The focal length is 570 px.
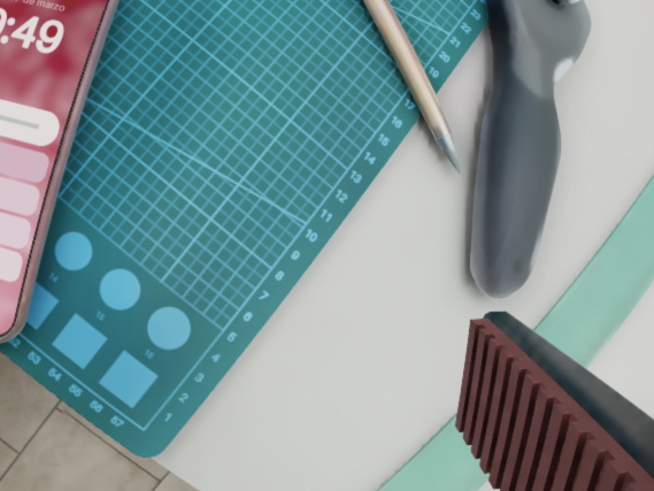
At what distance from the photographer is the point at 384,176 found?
239mm

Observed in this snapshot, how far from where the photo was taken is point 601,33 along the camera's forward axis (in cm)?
28.0

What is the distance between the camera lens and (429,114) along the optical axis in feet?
0.771

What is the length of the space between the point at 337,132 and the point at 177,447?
14.2 centimetres

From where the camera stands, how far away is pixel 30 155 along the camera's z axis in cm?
18.5

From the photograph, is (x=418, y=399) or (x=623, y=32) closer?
(x=418, y=399)

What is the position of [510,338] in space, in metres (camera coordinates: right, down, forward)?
(0.027, 0.014, 0.081)

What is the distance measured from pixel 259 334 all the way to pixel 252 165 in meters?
0.066

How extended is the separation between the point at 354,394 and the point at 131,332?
95 millimetres

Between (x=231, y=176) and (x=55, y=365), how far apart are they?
10.0cm

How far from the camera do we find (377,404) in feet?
0.782

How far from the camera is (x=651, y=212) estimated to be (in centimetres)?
28.5

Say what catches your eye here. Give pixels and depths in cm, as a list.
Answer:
- green ruler (625, 253): 27.8 cm
- grey rotary cutter (531, 33): 23.7 cm

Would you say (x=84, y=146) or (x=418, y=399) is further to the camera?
(x=418, y=399)

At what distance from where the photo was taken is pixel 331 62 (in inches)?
9.03

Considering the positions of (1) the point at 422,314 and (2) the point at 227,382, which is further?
(1) the point at 422,314

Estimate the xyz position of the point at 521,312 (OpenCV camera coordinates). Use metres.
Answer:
(0.092, 0.031, 0.260)

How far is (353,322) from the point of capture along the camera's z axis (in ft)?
0.771
